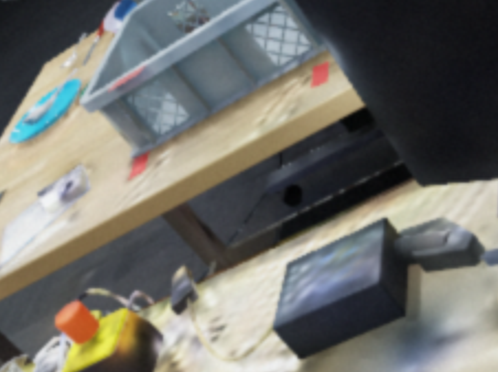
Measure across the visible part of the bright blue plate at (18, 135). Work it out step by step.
Physical size ≈ 17.0 cm
Opposite edges: (16, 142), (79, 80)
Size in the image = √((79 - 16)² + (142 - 80)²) = 88 px
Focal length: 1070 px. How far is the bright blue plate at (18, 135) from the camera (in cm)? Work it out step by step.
Depth = focal length · physical size / size in the image = 1070 · 17.0 / 88 = 206.7 cm
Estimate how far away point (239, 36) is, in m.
1.427
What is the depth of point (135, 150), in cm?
156.7
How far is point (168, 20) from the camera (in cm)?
172.9
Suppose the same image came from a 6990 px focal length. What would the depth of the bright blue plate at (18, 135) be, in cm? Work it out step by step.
Depth = focal length · physical size / size in the image = 6990 · 17.0 / 88 = 1350.3 cm
